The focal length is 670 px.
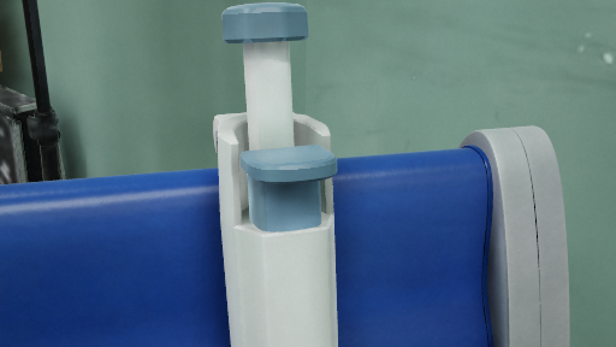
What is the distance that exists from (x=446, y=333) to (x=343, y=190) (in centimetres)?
5.0

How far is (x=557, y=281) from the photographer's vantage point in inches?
6.99

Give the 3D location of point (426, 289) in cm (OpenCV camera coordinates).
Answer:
(3.1, 3.1, 17.8)

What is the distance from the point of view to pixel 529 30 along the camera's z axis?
0.653m

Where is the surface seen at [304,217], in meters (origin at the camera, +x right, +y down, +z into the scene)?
(-0.001, 0.009, 0.132)

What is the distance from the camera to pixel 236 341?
146 mm

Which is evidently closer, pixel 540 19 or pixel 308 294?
pixel 308 294

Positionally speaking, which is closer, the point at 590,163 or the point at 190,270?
the point at 190,270

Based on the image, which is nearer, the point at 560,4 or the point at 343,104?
the point at 560,4

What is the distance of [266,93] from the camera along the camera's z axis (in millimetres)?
138

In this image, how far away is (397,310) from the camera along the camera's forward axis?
0.576 feet

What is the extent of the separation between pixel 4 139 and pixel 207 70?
57.1cm

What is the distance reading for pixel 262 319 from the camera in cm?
13.5

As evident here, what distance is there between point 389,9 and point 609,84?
0.258 m

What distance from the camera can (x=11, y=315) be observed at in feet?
0.479

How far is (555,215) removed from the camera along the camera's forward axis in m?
0.177

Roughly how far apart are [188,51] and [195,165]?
0.638 feet

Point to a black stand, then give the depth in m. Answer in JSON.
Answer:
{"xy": [45, 130], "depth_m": 0.843}
